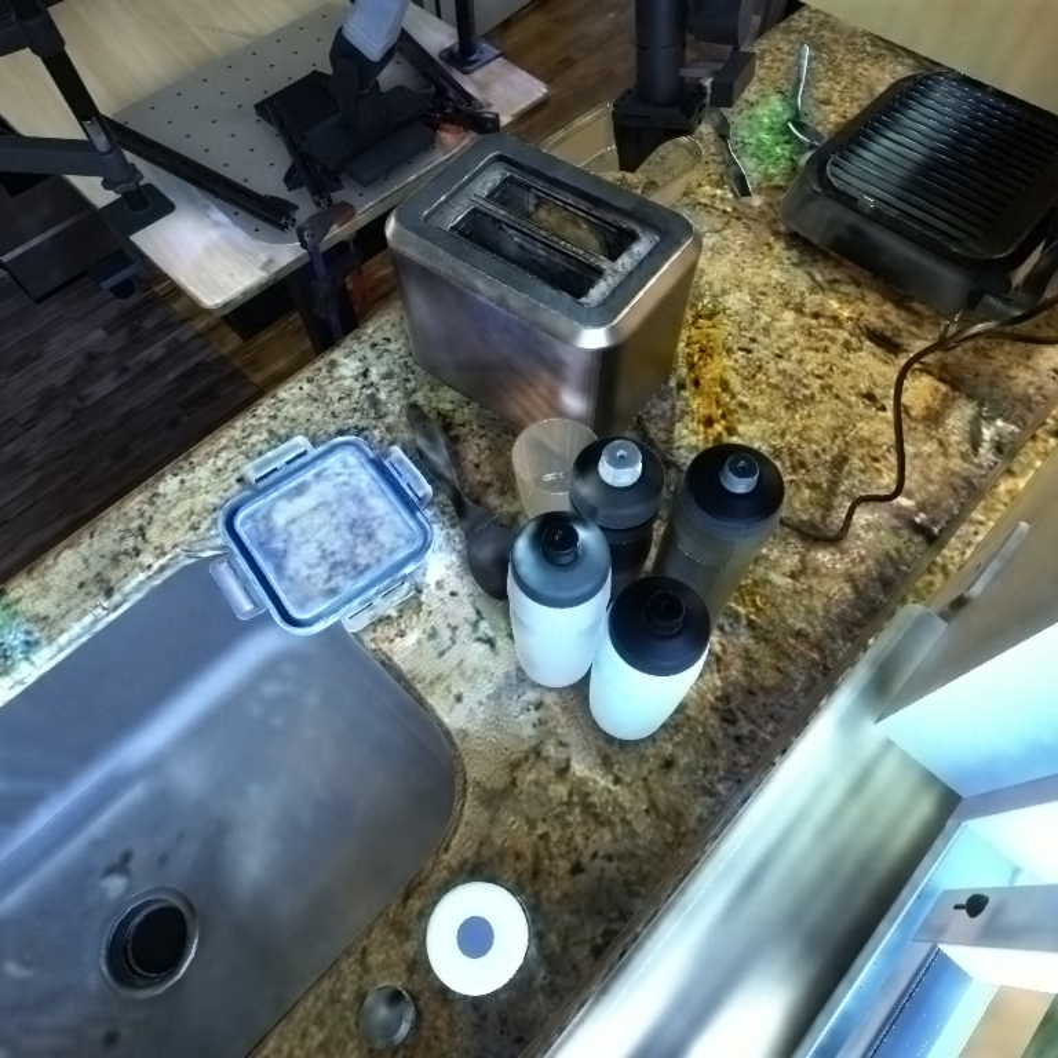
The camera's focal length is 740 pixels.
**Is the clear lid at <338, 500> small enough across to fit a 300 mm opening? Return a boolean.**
True

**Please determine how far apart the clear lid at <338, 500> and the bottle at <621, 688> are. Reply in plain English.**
Around 385 mm.

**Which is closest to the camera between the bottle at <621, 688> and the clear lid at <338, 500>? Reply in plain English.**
The bottle.

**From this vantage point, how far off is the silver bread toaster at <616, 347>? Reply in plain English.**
The depth is 614 mm.

